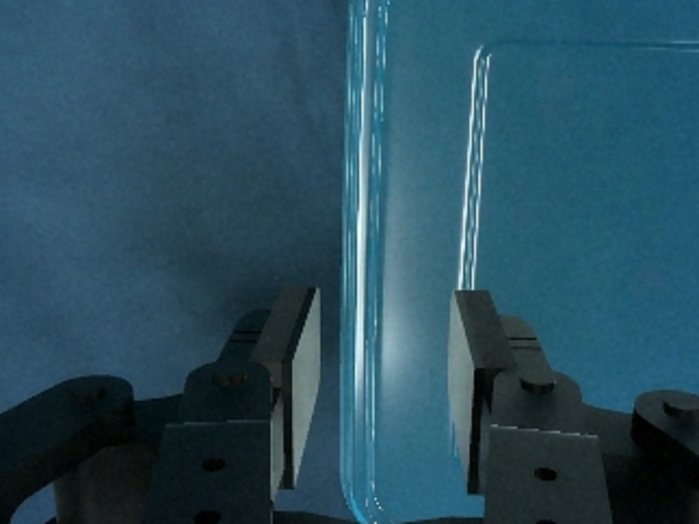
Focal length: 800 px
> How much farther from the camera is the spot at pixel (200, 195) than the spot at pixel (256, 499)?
3.2 inches farther.
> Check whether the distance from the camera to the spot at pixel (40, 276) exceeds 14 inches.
No.
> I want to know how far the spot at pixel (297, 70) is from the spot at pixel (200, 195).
Estimated: 1.3 inches.
